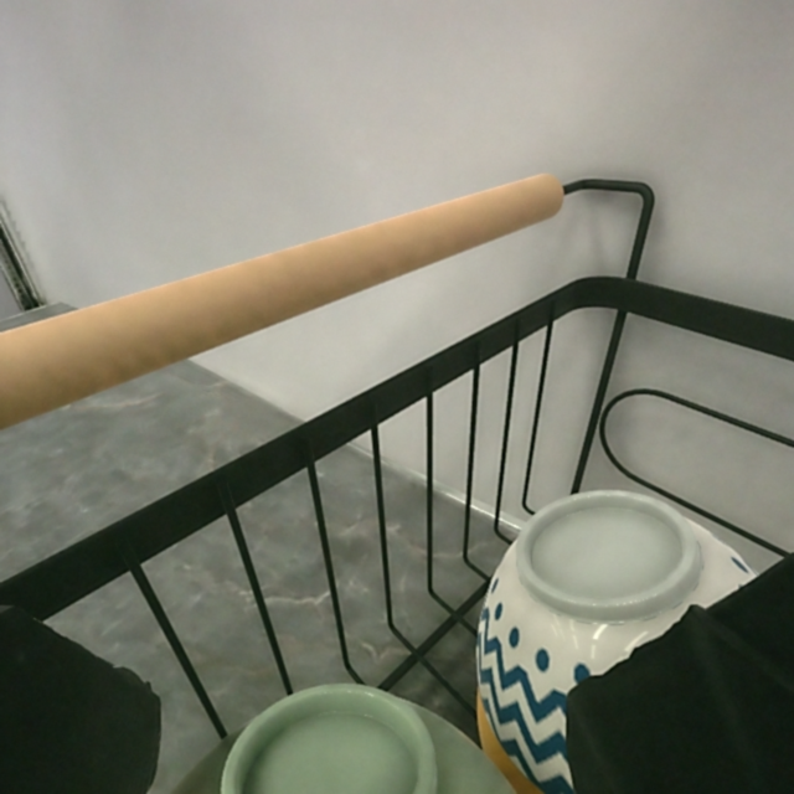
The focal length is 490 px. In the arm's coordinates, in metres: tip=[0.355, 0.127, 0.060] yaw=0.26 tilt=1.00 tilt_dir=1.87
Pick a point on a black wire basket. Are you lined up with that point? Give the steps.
Black wire basket: at (390, 251)
Spot straight below the gripper: below the picture
Error right in the picture ≈ 0.006 m
Error up in the picture ≈ 0.106 m
Picture right, in the arm's axes = (cos(yaw), sin(yaw)) = (cos(0.26), sin(0.26)) = (0.966, 0.257)
Picture up, in the arm's axes = (-sin(yaw), cos(yaw)) = (-0.257, 0.966)
Move = error right × picture right + error up × picture up = 0.006 × (0.966, 0.257) + 0.106 × (-0.257, 0.966) = (-0.021, 0.104) m
Goal = tip + move = (0.355, 0.127) + (-0.021, 0.104) = (0.334, 0.231) m
Length of the move = √((-0.021)² + 0.104²) = 0.106 m
Lined up (within 0.02 m)? 0.106 ≥ 0.02, so no
